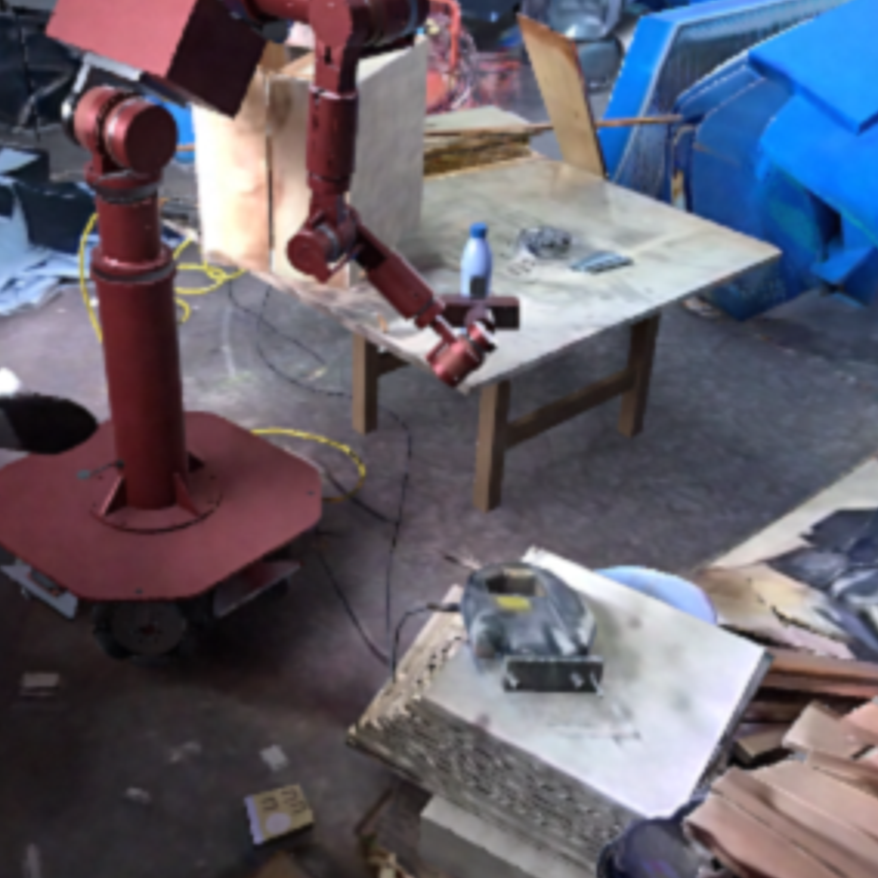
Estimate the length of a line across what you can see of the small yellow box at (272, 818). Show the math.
Actual size: about 10.1 cm
Endpoints: (247, 825), (309, 809)
Apparent size = sqrt((309 - 247)^2 + (825 - 809)^2) = 64 px
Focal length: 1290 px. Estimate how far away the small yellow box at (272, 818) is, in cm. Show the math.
Distance from the camera = focal length * actual size / apparent size = 1290 * 10.1 / 64 = 203.6 cm
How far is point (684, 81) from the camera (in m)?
3.855
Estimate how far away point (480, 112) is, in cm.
329.4
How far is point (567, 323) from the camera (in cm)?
253.0
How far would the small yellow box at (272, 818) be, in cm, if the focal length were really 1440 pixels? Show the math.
Distance from the camera = focal length * actual size / apparent size = 1440 * 10.1 / 64 = 227.2 cm
